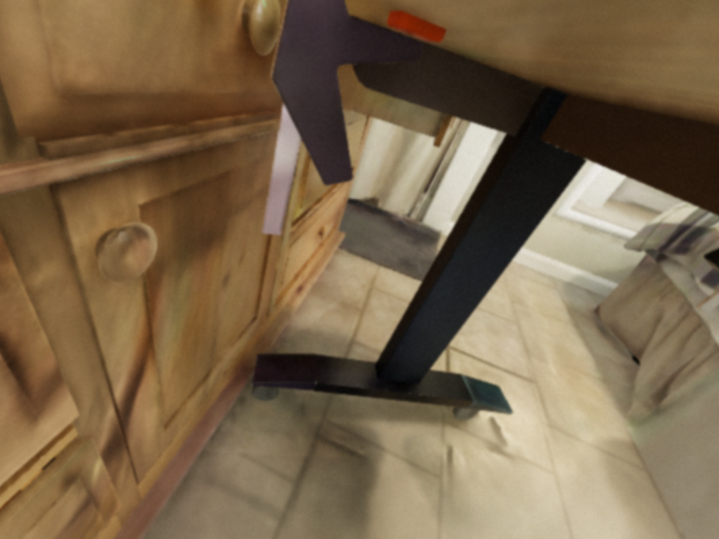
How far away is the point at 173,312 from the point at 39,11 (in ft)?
0.889

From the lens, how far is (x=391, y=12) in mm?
221

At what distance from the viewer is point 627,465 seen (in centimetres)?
90.3

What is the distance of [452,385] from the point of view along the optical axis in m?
0.719

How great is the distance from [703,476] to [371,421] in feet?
2.626

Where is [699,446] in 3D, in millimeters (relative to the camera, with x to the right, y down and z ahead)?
(825, 441, 835)

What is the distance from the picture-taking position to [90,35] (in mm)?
143

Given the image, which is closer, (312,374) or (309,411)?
(312,374)

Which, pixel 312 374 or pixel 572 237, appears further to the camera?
pixel 572 237

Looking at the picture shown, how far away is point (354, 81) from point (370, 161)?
3.694 ft

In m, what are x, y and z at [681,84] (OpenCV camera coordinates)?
(0.156, -0.091, 0.169)

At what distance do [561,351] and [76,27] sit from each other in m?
1.495

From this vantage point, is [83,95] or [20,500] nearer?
[83,95]

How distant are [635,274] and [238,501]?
5.058 feet

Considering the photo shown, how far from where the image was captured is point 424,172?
1.563m

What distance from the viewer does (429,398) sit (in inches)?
26.66

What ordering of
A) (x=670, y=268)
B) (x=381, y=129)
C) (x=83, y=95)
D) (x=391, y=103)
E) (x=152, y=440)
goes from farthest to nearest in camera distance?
(x=381, y=129)
(x=670, y=268)
(x=391, y=103)
(x=152, y=440)
(x=83, y=95)

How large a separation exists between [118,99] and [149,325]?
0.203 meters

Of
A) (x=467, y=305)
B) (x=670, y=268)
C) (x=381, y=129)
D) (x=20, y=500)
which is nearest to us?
(x=20, y=500)

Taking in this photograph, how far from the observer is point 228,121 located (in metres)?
0.280

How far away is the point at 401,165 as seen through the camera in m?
1.555

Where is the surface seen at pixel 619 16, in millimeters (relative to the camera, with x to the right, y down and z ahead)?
(80, -80, 107)

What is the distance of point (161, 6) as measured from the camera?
175mm
